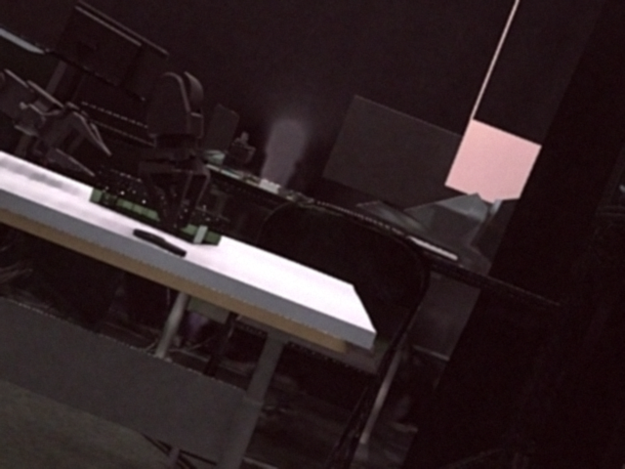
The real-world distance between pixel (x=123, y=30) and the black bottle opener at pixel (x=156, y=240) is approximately 28 cm.
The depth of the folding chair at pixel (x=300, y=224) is 208 cm.
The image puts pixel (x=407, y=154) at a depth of 303 cm.
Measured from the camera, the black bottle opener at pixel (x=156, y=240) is 113 cm away.
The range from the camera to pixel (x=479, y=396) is 243 cm.
